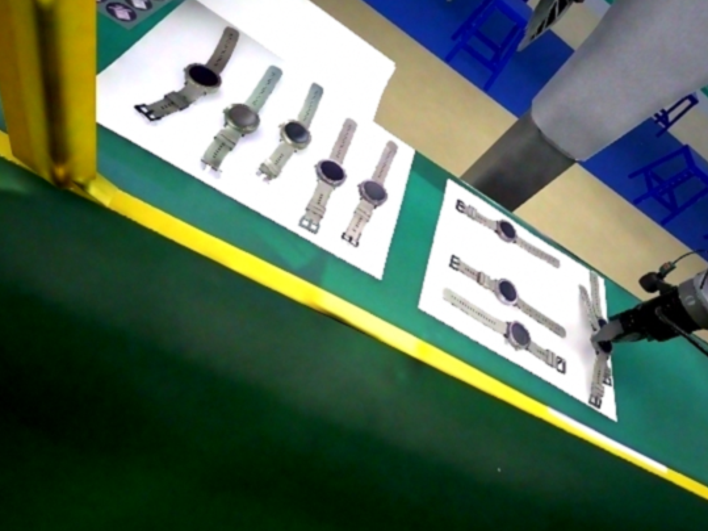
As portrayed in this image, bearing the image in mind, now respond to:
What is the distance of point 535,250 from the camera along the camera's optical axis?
0.794 metres

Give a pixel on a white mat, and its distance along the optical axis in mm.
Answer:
(179, 37), 641 mm

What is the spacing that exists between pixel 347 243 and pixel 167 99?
11.57 inches

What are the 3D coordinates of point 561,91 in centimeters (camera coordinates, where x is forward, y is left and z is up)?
(70.7, -36.3, 30.3)

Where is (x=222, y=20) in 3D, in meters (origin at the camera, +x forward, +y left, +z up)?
(0.701, 0.204, 0.388)

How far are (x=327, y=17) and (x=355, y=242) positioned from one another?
0.633 m

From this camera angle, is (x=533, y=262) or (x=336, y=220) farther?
(x=533, y=262)

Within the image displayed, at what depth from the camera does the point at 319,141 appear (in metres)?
0.670

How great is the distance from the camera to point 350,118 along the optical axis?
2.380 ft

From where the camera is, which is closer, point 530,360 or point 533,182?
point 530,360

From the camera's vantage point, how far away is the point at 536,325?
27.44 inches

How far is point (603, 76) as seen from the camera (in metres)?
0.649

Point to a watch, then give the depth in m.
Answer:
(223, 143), 0.578 m

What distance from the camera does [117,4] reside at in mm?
618

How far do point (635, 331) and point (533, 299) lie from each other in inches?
6.52

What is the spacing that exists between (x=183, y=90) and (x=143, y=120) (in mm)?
77

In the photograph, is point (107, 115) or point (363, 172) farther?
point (363, 172)

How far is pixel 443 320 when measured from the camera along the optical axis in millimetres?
609

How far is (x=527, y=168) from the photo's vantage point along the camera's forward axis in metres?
0.833
